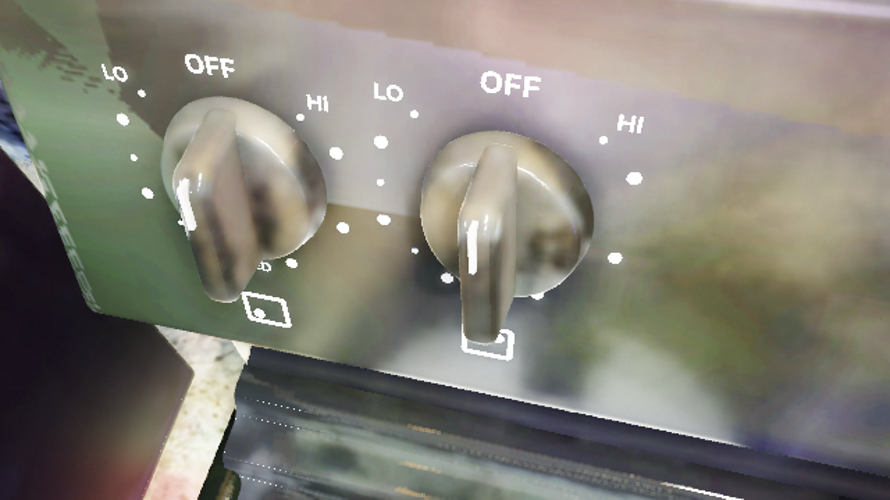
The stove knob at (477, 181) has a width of 1.7 inches.
